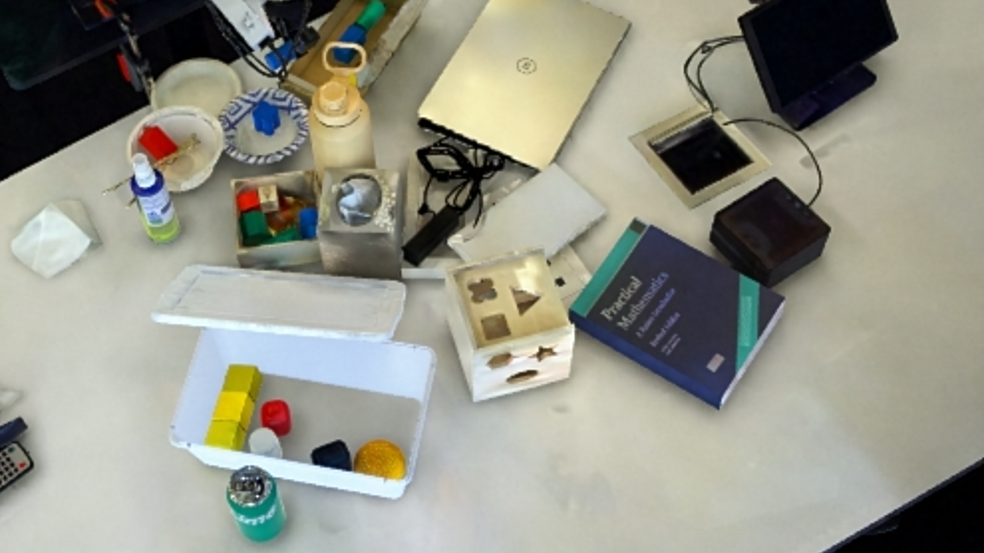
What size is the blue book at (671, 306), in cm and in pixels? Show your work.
Physical size ≈ 24.1 cm
Endpoints: (600, 266), (755, 355)
Size in pixels = sqrt((755 - 600)^2 + (355 - 266)^2) = 179 px
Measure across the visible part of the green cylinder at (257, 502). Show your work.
Physical size ≈ 6.2 cm
Endpoints: (232, 511), (280, 495)
Size in pixels = sqrt((280 - 232)^2 + (511 - 495)^2) = 51 px
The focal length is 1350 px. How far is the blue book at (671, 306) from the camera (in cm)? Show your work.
Distance = focal length * physical size / size in pixels = 1350 * 24.1 / 179 = 181.8 cm
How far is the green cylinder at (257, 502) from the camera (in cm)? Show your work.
Distance = focal length * physical size / size in pixels = 1350 * 6.2 / 51 = 164.1 cm
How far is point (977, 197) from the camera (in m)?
1.999
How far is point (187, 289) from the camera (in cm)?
193.8
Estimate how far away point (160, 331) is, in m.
1.982
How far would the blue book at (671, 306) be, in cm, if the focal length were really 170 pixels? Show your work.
Distance = focal length * physical size / size in pixels = 170 * 24.1 / 179 = 22.9 cm
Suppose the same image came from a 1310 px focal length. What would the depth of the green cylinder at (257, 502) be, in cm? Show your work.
Distance = focal length * physical size / size in pixels = 1310 * 6.2 / 51 = 159.3 cm
